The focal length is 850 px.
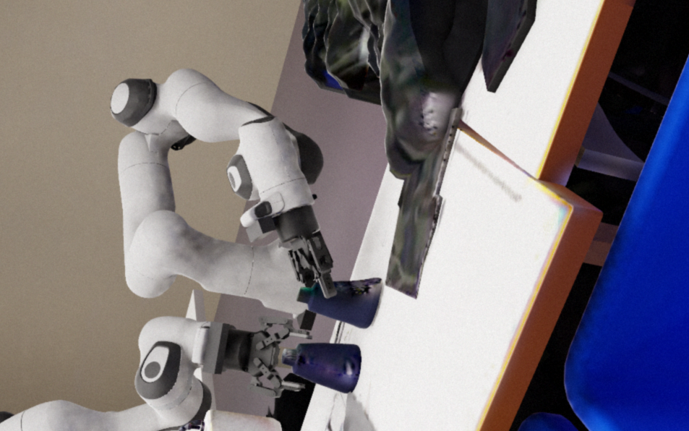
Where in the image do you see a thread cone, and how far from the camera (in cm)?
(347, 359), 151.4 cm

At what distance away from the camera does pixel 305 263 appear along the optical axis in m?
1.481

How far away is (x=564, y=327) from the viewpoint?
5.367 feet

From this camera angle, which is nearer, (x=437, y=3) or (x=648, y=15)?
(x=437, y=3)

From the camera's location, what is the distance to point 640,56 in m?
2.118

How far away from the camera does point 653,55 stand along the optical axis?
212.7 cm

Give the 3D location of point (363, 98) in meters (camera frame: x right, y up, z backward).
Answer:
(0.047, 0.290, -2.120)

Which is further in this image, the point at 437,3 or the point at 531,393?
the point at 531,393

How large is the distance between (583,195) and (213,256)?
30.88 inches

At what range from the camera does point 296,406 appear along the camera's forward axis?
3.088m

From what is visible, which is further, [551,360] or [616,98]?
[616,98]

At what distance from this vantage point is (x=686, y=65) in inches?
40.80

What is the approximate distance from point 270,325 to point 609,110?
1105 mm

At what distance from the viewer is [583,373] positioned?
1.129m

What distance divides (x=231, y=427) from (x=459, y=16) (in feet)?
2.525

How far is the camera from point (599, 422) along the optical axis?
106.5 centimetres

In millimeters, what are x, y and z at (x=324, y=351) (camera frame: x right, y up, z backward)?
(-35, -240, -1513)

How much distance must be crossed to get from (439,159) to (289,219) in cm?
29.7
